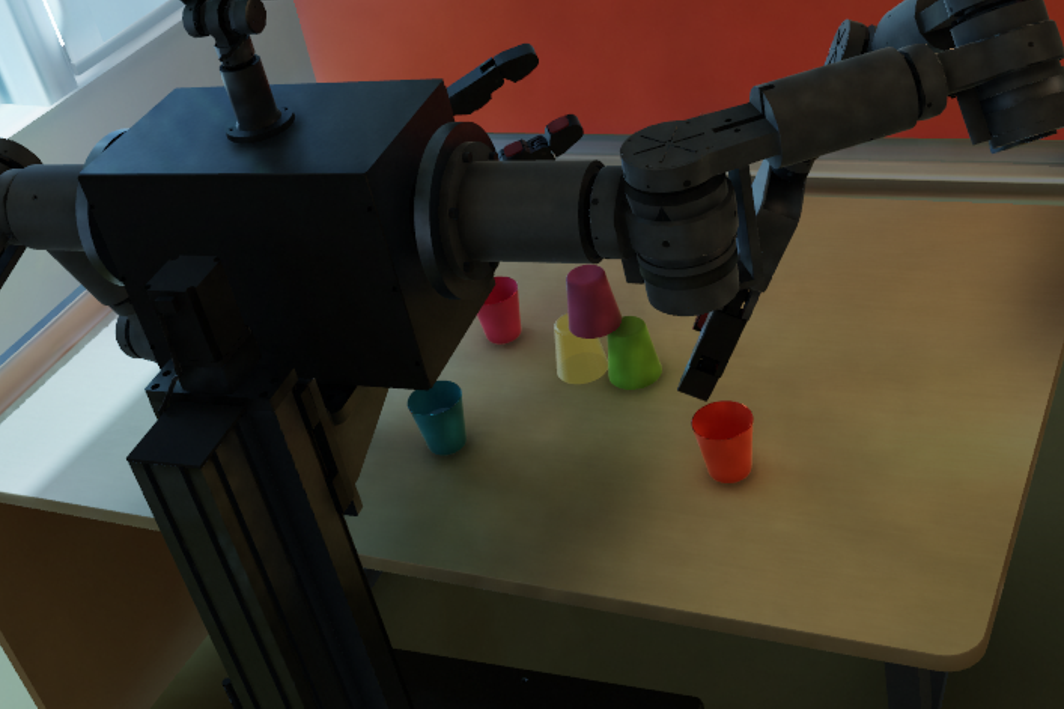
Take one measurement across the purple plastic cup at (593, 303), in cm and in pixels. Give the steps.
Actual size ≈ 10.1 cm
Endpoints: (591, 265), (595, 338)
Apparent size = √((595 − 591)² + (338 − 265)²) = 73 px
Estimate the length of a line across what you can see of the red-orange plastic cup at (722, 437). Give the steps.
Actual size ≈ 10.2 cm
Endpoints: (722, 400), (722, 482)
Apparent size = 482 − 400 = 82 px
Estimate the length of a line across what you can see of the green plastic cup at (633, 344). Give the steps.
Actual size ≈ 10.2 cm
Endpoints: (632, 316), (635, 389)
Apparent size = √((635 − 632)² + (389 − 316)²) = 73 px
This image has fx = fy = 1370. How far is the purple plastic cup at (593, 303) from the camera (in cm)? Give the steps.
Depth = focal length × actual size ÷ apparent size = 1370 × 10.1 ÷ 73 = 189.5 cm
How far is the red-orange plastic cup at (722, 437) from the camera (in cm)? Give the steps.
Depth = focal length × actual size ÷ apparent size = 1370 × 10.2 ÷ 82 = 170.4 cm
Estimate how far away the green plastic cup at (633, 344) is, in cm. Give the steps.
Depth = focal length × actual size ÷ apparent size = 1370 × 10.2 ÷ 73 = 191.4 cm
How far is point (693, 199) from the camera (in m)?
1.142
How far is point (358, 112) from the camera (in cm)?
129.0
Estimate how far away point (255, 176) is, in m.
1.227
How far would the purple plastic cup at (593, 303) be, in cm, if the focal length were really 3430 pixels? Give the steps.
Depth = focal length × actual size ÷ apparent size = 3430 × 10.1 ÷ 73 = 474.6 cm
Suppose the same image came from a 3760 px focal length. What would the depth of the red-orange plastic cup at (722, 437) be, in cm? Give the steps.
Depth = focal length × actual size ÷ apparent size = 3760 × 10.2 ÷ 82 = 467.7 cm
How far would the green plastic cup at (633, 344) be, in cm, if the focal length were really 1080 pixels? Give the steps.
Depth = focal length × actual size ÷ apparent size = 1080 × 10.2 ÷ 73 = 150.9 cm
